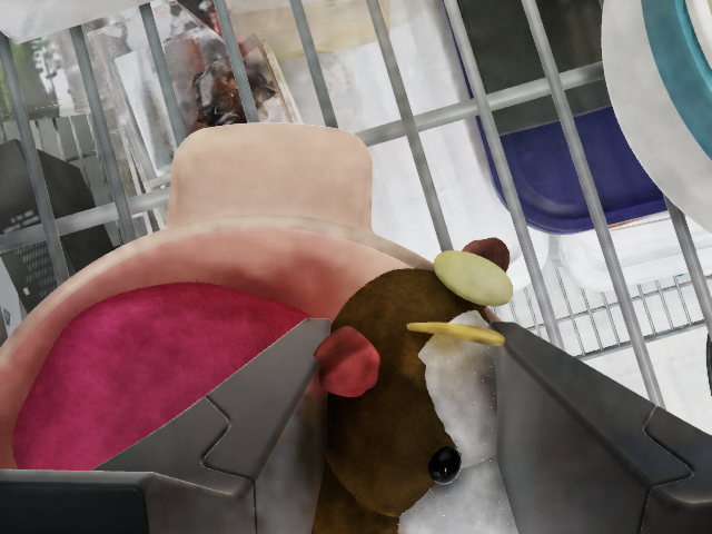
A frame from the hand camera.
### Of point 117,265 and point 76,257, which is a longer way from the camera? Tell me briefly.
Point 76,257.

### How distant is point 76,257 from point 179,299? Tell me briefly.
roughly 57.7 cm

### Could you check which is nearer to the camera, point 270,363 or point 179,299? Tell me briefly.
Point 270,363, by the look of it.

### Point 278,418 — depth? Tell me briefly.
Maybe 7.2 cm.

### If I'm looking through this camera, how far away is point 335,323? Tell me briefly.
I'd say 10.6 cm.

### What's the depth of point 26,221 in this frame? Tell me briefly.
65.1 cm or so.

